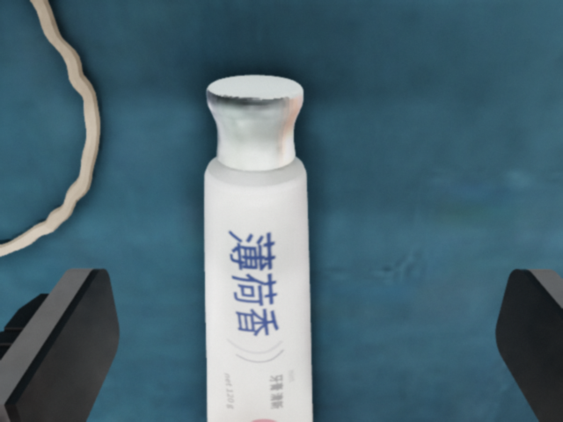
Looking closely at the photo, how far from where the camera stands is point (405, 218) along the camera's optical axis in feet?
0.605

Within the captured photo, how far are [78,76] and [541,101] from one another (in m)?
0.159

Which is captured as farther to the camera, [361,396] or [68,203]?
[361,396]

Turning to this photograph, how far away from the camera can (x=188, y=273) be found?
0.196 meters

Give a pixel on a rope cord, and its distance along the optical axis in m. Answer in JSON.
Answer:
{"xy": [11, 245], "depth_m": 0.185}

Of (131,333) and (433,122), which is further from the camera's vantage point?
(131,333)

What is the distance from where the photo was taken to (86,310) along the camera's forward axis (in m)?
0.089

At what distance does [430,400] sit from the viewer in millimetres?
228

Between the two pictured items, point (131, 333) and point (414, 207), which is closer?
point (414, 207)

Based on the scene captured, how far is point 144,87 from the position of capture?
16.2 centimetres

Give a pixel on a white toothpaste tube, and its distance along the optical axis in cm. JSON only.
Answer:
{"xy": [247, 339], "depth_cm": 17.8}

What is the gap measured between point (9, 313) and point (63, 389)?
0.151 m

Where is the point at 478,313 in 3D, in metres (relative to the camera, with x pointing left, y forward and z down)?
(-0.086, 0.205, 0.045)

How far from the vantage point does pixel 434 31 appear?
15.4cm

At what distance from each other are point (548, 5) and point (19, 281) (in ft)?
0.733

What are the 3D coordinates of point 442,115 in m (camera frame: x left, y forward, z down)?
(-0.057, 0.166, -0.034)

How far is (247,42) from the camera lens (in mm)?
156

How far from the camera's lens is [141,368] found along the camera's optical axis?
0.720ft
